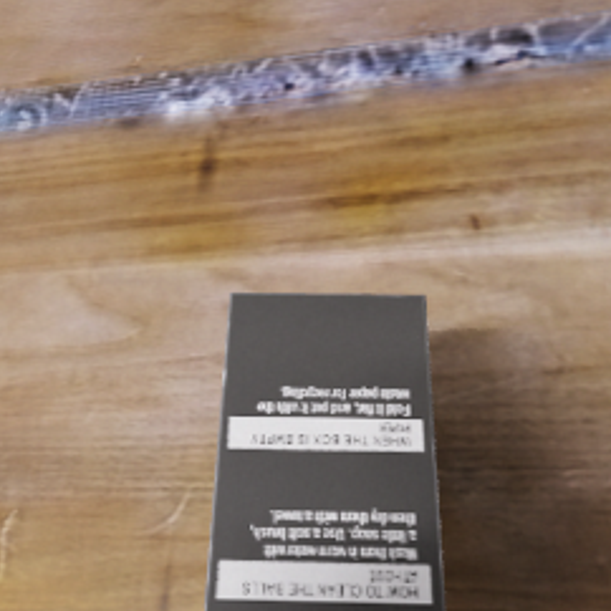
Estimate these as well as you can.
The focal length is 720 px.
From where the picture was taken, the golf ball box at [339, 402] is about 146 millimetres away.
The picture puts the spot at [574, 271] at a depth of 229 millimetres.
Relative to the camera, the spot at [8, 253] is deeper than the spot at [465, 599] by 81 millimetres.
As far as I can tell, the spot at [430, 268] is 239 millimetres from the camera.
